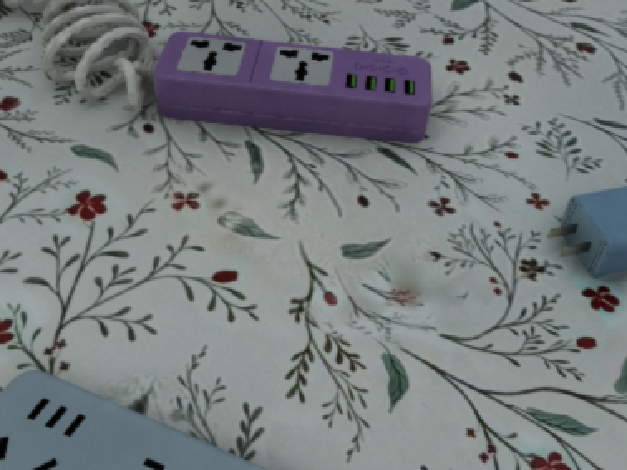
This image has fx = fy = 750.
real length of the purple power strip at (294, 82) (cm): 16.7
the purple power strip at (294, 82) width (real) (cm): 5.3
